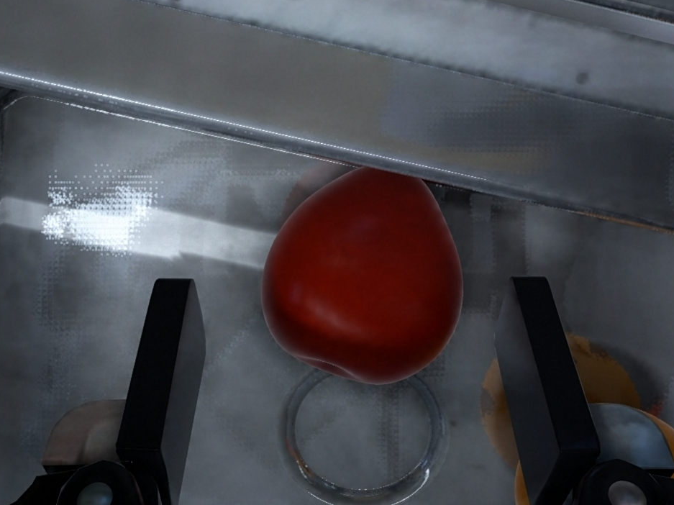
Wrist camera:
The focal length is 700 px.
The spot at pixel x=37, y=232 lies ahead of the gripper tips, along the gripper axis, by three centimetres.
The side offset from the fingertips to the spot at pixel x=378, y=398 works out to one centimetre right.
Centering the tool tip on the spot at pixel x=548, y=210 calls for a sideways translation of five centimetres right.
